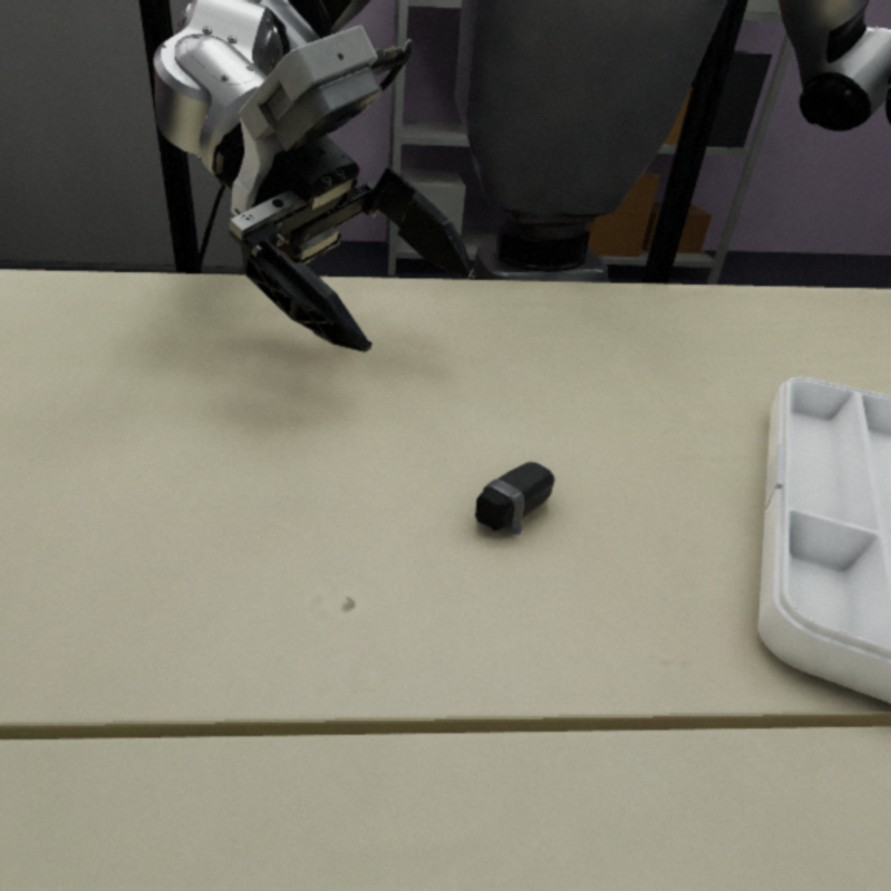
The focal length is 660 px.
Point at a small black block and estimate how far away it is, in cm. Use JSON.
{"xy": [520, 494], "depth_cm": 26.5}
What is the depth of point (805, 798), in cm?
18.2
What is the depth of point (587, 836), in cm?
17.2
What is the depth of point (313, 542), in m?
0.263
